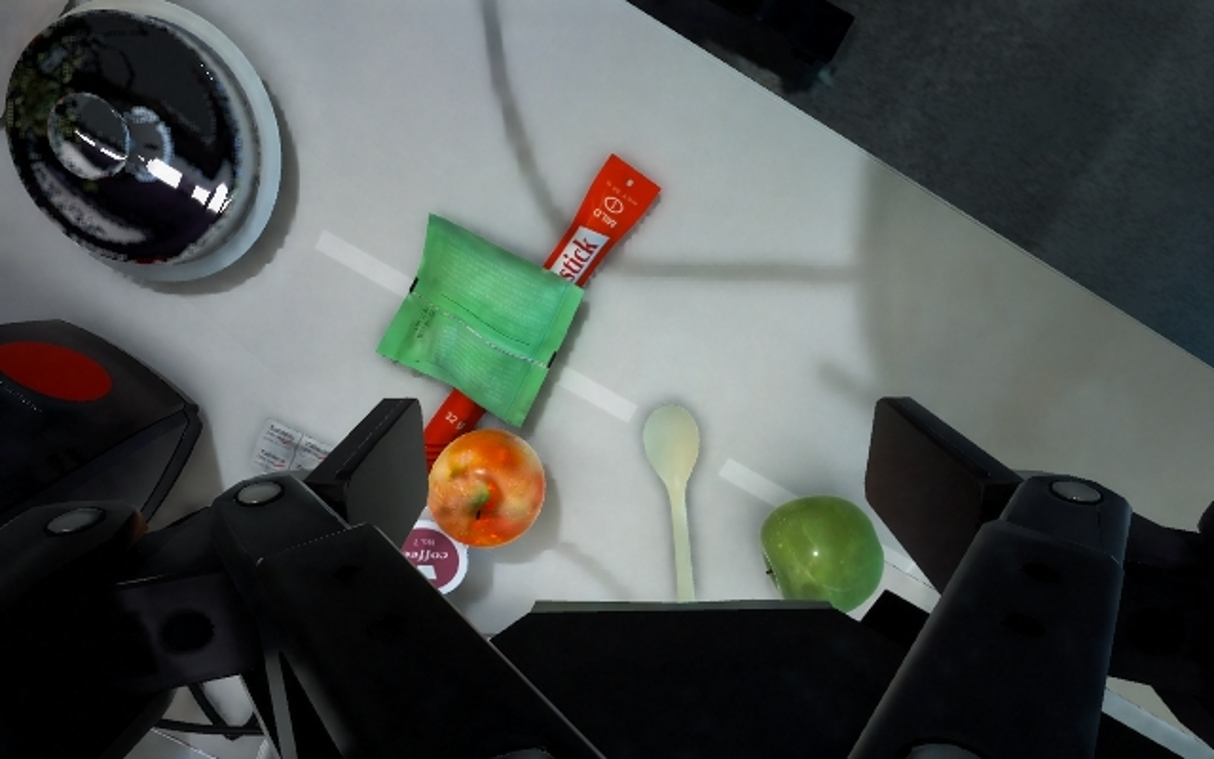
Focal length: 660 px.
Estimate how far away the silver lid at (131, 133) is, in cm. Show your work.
Actual size ≈ 12.7 cm
Edge pixels: (131, 13), (131, 263)
Apparent size = 263 − 13 = 250 px
Distance from the camera = focal length × actual size / apparent size = 660 × 12.7 / 250 = 33.5 cm
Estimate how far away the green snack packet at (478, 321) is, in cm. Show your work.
Actual size ≈ 9.7 cm
Edge pixels: (409, 288), (553, 358)
Apparent size = √((553 − 409)² + (358 − 288)²) = 160 px
Distance from the camera = focal length × actual size / apparent size = 660 × 9.7 / 160 = 40.0 cm
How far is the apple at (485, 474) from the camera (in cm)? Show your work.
Actual size ≈ 6.8 cm
Edge pixels: (485, 428), (485, 548)
Apparent size = 548 − 428 = 120 px
Distance from the camera = focal length × actual size / apparent size = 660 × 6.8 / 120 = 37.4 cm
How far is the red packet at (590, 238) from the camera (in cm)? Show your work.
Actual size ≈ 7.2 cm
Edge pixels: (565, 277), (636, 170)
Apparent size = √((636 − 565)² + (277 − 170)²) = 128 px
Distance from the camera = focal length × actual size / apparent size = 660 × 7.2 / 128 = 37.1 cm
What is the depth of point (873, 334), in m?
0.393
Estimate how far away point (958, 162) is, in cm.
117.0
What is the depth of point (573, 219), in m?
0.384
